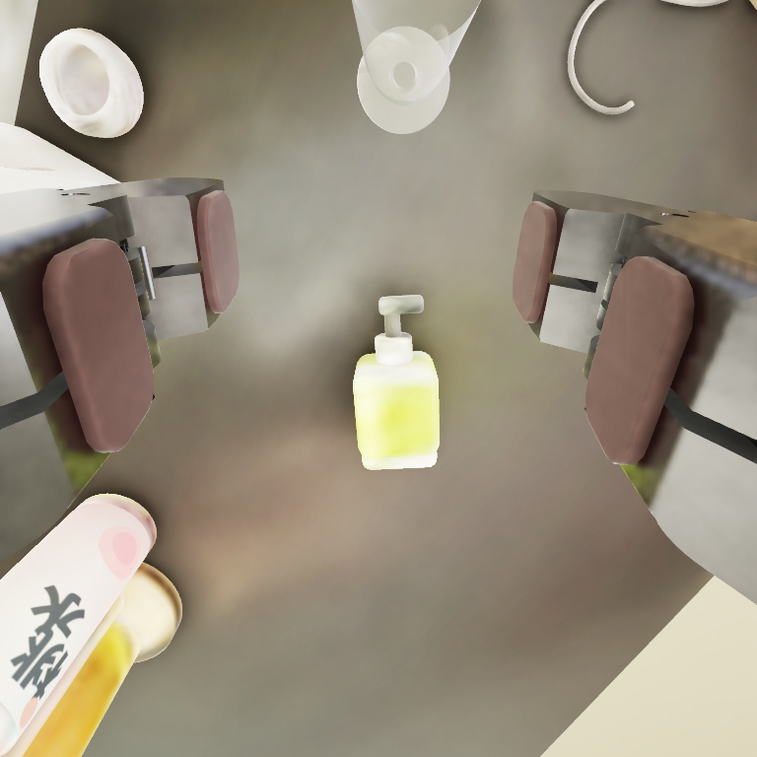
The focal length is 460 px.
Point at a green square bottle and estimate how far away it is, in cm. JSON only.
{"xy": [403, 434], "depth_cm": 28.9}
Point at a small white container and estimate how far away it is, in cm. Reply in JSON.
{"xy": [71, 72], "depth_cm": 26.2}
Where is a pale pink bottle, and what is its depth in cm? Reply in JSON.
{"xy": [53, 574], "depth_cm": 28.5}
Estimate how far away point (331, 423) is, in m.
0.345
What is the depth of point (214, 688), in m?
0.445
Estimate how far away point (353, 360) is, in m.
0.328
